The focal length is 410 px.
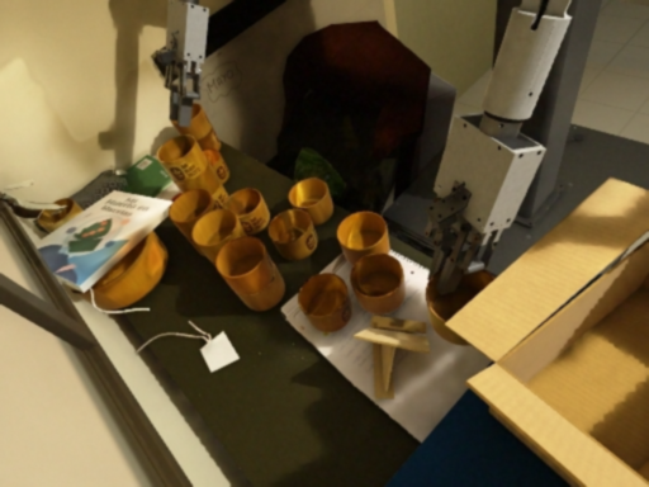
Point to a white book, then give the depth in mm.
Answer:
(115, 233), 793 mm

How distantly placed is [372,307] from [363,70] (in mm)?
932

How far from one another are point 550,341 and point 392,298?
0.768ft

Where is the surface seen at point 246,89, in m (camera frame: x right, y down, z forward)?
(-0.238, -0.470, 1.249)

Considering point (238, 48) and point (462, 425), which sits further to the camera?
point (238, 48)

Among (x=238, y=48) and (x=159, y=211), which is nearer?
(x=159, y=211)

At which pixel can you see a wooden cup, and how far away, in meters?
[317, 208], 0.799 meters

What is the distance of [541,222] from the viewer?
3.540 feet

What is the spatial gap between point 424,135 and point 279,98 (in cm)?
50.9

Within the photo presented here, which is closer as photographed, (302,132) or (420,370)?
(420,370)

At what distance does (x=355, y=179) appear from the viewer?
1.23 metres

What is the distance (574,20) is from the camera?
698 millimetres

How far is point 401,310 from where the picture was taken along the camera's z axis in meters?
0.67

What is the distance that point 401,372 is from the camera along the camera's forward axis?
1.991 feet

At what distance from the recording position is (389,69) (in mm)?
1301

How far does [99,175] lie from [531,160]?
1044 mm

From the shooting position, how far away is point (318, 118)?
4.707 ft

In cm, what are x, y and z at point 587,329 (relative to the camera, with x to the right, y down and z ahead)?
(33.9, 11.0, 52.8)

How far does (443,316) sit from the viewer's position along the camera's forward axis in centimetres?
54.2

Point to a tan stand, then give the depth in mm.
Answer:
[384, 368], 600 mm
